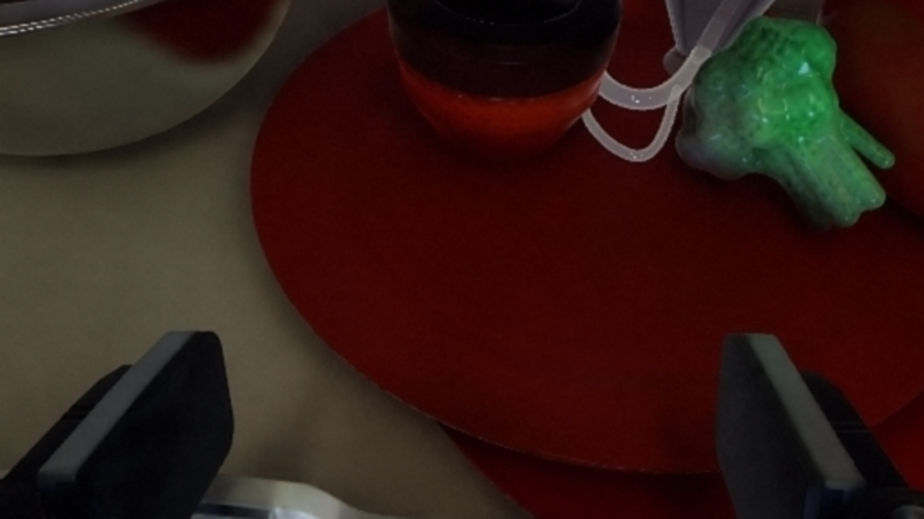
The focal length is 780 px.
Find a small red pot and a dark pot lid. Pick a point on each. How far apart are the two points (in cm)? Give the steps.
Small red pot: pixel (521, 127), depth: about 22.3 cm
Dark pot lid: pixel (546, 7), depth: about 21.9 cm
Difference across the image: about 3.4 cm
Depth difference = 22.3 - 21.9 = 0.4 cm
Distance = sqrt(difference across the image^2 + depth difference^2) = sqrt(3.4^2 + 0.4^2) = 3.4 cm
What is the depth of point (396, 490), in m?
0.173
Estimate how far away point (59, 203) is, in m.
0.226
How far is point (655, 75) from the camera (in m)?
0.280
